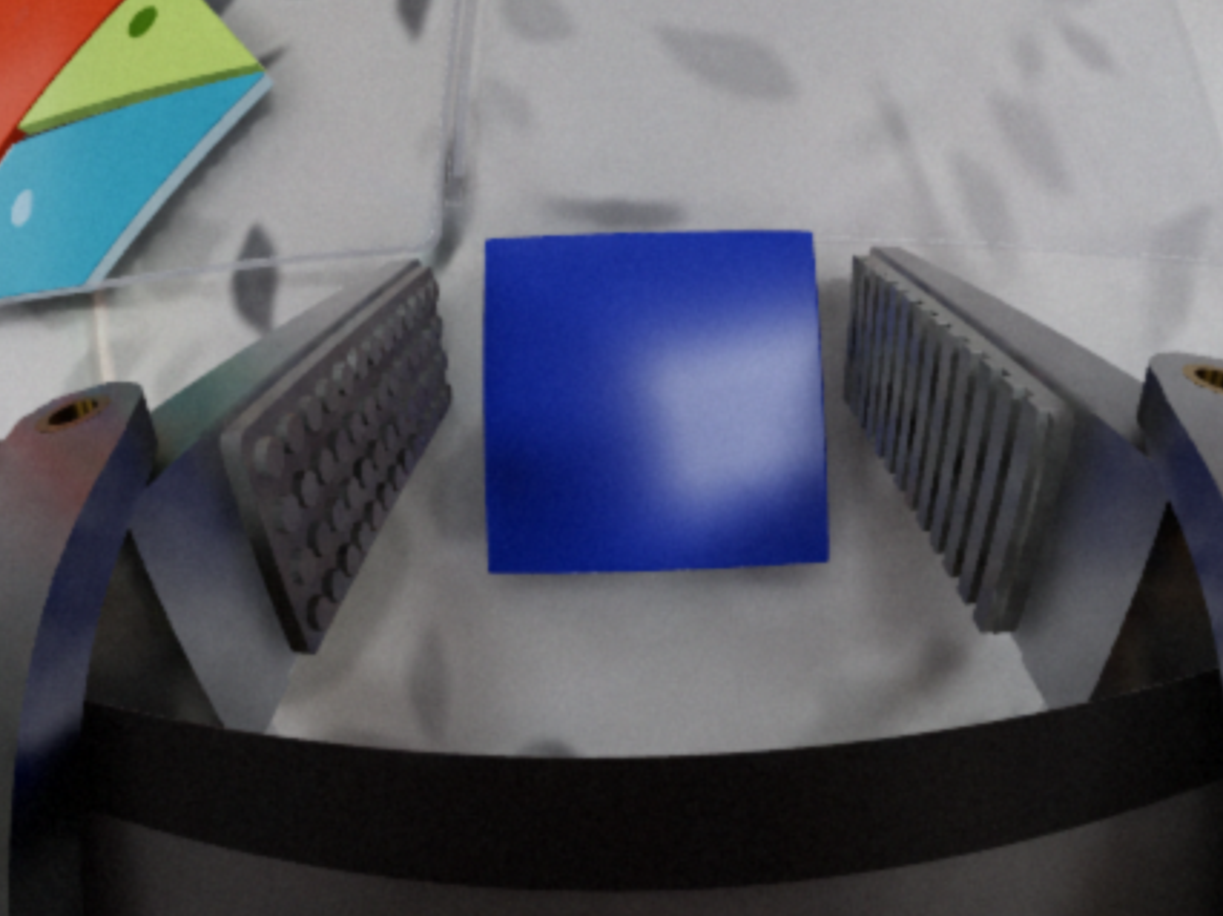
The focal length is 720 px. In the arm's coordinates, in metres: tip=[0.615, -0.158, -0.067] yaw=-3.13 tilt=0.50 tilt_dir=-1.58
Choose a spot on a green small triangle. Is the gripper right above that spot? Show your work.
Green small triangle: at (107, 67)
Spot straight below the gripper: (646, 329)
Gap right in the image: about -0.107 m
Gap up in the image: about 0.059 m
Image right, in the arm's axes = (cos(yaw), sin(yaw)) = (cos(-3.13), sin(-3.13)) = (-1.000, -0.012)
Image up, in the arm's axes = (-sin(yaw), cos(yaw)) = (0.012, -1.000)
Move = gap right * image right + gap up * image up = -0.107 * (-1.000, -0.012) + 0.059 * (0.012, -1.000) = (0.108, -0.058) m
New position = tip + move = (0.615, -0.158) + (0.108, -0.058) = (0.723, -0.216) m
Length of the move = sqrt(0.108^2 + (-0.058)^2) = 0.123 m
Lined up (within 0.02 m)? 0.123 >= 0.02, so no
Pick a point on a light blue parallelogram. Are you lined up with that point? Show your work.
Light blue parallelogram: at (64, 211)
Spot straight below the gripper: (646, 329)
Gap right in the image: about -0.111 m
Gap up in the image: about 0.028 m
Image right, in the arm's axes = (cos(yaw), sin(yaw)) = (cos(-3.13), sin(-3.13)) = (-1.000, -0.012)
Image up, in the arm's axes = (-sin(yaw), cos(yaw)) = (0.012, -1.000)
Move = gap right * image right + gap up * image up = -0.111 * (-1.000, -0.012) + 0.028 * (0.012, -1.000) = (0.111, -0.027) m
New position = tip + move = (0.615, -0.158) + (0.111, -0.027) = (0.726, -0.185) m
Length of the move = sqrt(0.111^2 + (-0.027)^2) = 0.114 m
Lined up (within 0.02 m)? 0.114 >= 0.02, so no
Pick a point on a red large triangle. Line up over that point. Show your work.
Red large triangle: at (7, 64)
Spot straight below the gripper: (646, 329)
Gap right in the image: about -0.147 m
Gap up in the image: about 0.072 m
Image right, in the arm's axes = (cos(yaw), sin(yaw)) = (cos(-3.13), sin(-3.13)) = (-1.000, -0.012)
Image up, in the arm's axes = (-sin(yaw), cos(yaw)) = (0.012, -1.000)
Move = gap right * image right + gap up * image up = -0.147 * (-1.000, -0.012) + 0.072 * (0.012, -1.000) = (0.148, -0.070) m
New position = tip + move = (0.615, -0.158) + (0.148, -0.070) = (0.763, -0.228) m
Length of the move = sqrt(0.148^2 + (-0.070)^2) = 0.164 m
Lined up before moving (within 0.02 m)? 0.164 >= 0.02, so no
